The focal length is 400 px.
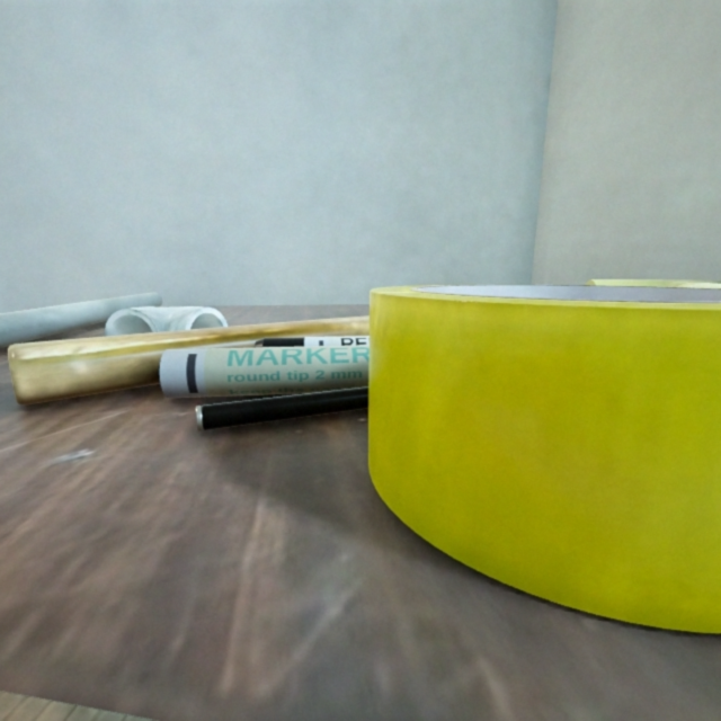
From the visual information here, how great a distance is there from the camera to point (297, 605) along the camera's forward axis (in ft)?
0.20

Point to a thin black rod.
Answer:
(310, 402)

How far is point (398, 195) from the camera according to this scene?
682 mm

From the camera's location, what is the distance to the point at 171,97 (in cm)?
59.4

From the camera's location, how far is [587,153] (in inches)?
23.93

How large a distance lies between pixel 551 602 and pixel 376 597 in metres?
0.03

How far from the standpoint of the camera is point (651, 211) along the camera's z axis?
0.50 meters

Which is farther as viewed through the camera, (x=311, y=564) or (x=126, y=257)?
(x=126, y=257)

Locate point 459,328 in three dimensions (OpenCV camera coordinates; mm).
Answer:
(15, -5, 63)

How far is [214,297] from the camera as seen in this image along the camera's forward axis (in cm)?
66.3

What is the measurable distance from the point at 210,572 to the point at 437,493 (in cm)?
4.1

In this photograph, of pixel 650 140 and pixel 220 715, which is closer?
pixel 220 715

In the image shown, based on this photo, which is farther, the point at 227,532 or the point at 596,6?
the point at 596,6

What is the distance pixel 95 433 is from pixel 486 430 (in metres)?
0.12

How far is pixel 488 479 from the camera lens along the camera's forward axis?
0.209 feet

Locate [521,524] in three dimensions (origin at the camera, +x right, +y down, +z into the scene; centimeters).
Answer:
(2.4, 2.5, 6.2)

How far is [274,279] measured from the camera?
67.4cm

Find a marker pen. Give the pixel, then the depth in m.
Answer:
(348,371), 0.160 m

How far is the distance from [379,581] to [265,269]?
2.131ft
